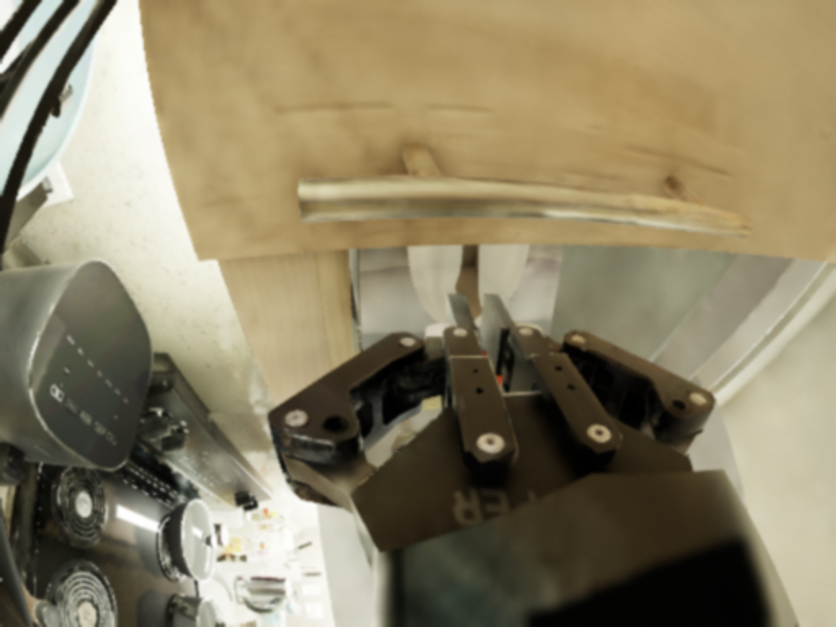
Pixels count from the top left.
What three-part shift, in the hand's frame, reaches point x=761, y=173 (inches)? A rough figure will do. Answer: Travel 7 inches right, 3 inches up and 0 inches forward.
Please tell me how far I should go up or down in the gripper's frame to center on point x=297, y=262. [inches] A rough figure will do. Answer: Around 1 inch up, I think.
Determine whether point x=340, y=327 is within 2 inches of the end-effector fingertips. Reply YES or NO. Answer: NO
